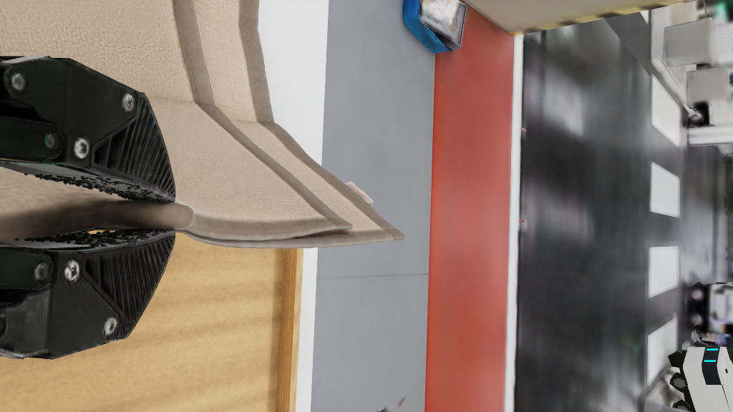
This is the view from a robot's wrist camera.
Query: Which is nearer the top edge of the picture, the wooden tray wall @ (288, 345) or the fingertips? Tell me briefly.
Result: The fingertips are closer to the top edge than the wooden tray wall @ (288, 345).
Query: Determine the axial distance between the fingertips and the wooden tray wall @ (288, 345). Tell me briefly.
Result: Around 29.3 cm forward.
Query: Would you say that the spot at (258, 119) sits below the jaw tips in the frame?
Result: No.
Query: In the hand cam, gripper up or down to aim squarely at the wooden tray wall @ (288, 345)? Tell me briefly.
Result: Down, in its own frame.
